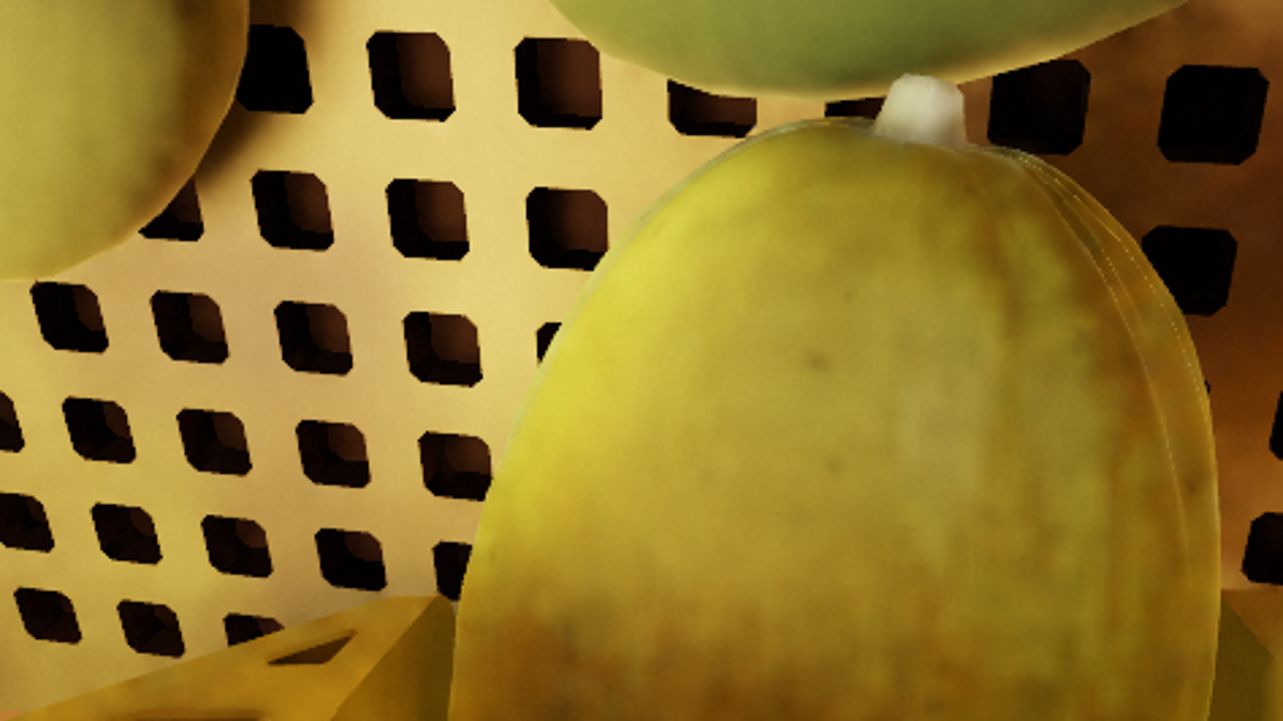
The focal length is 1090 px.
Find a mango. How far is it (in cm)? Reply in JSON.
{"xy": [861, 654], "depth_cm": 6.2}
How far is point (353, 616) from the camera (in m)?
0.086
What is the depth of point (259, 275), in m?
0.151
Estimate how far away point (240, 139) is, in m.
0.144
